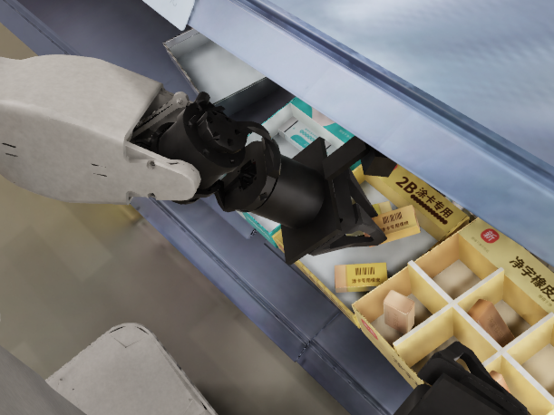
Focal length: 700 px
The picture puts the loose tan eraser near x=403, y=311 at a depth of 63 centimetres.
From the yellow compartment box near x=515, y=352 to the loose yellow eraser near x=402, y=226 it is 15 centimetres.
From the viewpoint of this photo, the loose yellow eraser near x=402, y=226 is 68 centimetres away.
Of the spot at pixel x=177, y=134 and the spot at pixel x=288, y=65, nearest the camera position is the spot at pixel x=288, y=65.
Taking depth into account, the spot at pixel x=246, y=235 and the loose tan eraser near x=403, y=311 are 22 centimetres apart.
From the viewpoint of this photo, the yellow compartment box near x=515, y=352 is 60 centimetres away.
